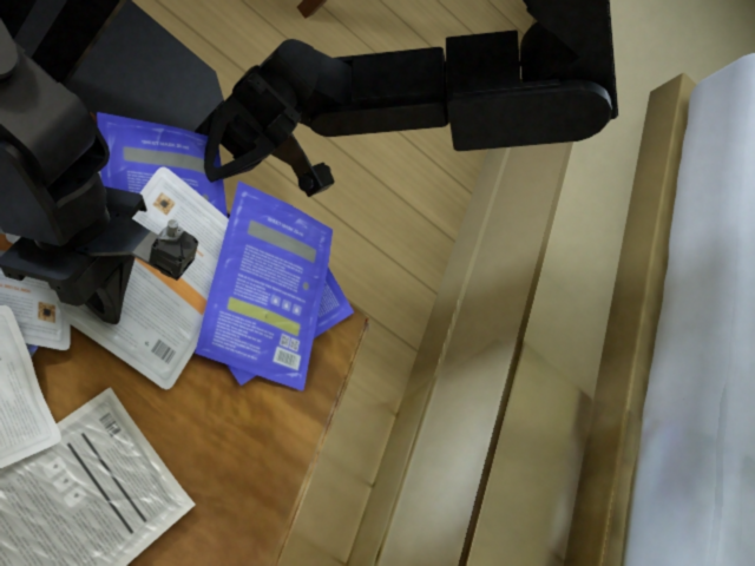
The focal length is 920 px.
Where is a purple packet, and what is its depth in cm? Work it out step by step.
Location: (287, 242)
Opposite edges: (248, 372), (290, 205)
Apparent span = sqrt((290 - 248)^2 + (372 - 205)^2) = 172 px
True span ≈ 16.8 cm
Distance = focal length * true span / apparent span = 920 * 16.8 / 172 = 89.9 cm
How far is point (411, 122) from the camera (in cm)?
100.0
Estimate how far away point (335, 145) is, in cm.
211.2
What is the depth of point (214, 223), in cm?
84.2
